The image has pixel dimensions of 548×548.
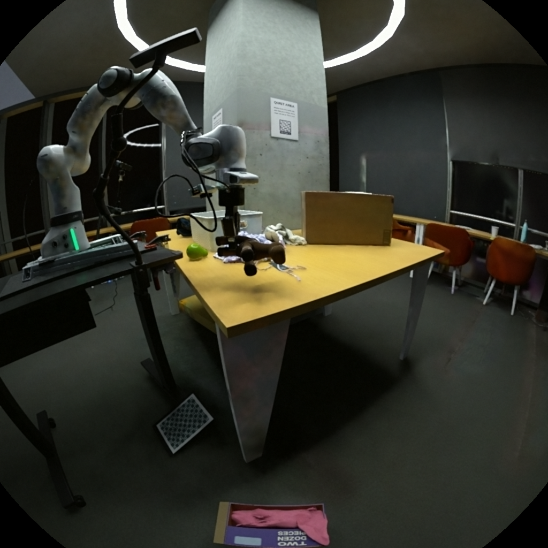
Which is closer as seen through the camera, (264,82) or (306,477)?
(306,477)

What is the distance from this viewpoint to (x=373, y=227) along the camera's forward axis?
3.698ft

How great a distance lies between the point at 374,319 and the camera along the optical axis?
1.887 meters

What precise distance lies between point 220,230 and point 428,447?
4.674 ft

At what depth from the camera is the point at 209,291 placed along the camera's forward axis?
2.121 feet

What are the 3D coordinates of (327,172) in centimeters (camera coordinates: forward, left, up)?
(164.8, -40.6, 77.0)

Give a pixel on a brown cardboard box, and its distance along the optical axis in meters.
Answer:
(336, 210), 1.111 meters

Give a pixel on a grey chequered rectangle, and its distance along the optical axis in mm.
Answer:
(182,417), 911 mm

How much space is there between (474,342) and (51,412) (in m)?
3.007

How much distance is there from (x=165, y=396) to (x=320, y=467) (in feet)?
2.931

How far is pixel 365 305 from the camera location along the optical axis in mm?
2138

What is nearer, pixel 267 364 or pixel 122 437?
pixel 267 364

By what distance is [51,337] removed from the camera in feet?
1.460

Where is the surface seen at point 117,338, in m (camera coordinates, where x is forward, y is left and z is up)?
(1.597, 1.278, -0.526)

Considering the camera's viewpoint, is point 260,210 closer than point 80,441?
No

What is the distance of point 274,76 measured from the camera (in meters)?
1.192

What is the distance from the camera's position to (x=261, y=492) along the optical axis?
0.640 meters

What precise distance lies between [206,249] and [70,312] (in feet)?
2.329

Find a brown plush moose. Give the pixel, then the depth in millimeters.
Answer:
(253, 248), 613 millimeters

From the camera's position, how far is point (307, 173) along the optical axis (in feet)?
5.096
